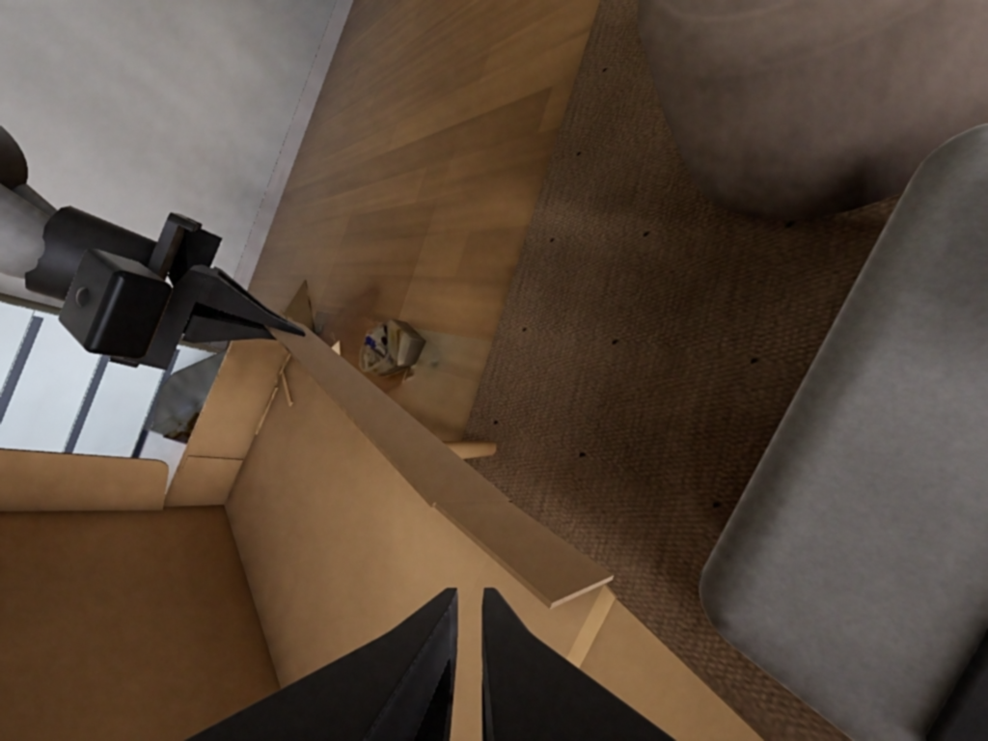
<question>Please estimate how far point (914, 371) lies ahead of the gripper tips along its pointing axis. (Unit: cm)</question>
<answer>18.1</answer>
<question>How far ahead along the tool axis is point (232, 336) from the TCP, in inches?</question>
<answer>7.1</answer>
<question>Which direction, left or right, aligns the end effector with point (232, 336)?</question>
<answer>left</answer>
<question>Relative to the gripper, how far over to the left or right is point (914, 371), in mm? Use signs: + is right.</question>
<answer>310</answer>
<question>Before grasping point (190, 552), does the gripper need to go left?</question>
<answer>Yep</answer>
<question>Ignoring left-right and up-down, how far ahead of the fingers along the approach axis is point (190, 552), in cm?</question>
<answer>21.4</answer>
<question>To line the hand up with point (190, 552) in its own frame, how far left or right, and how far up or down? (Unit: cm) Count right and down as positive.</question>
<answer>(-24.4, 9.8)</answer>
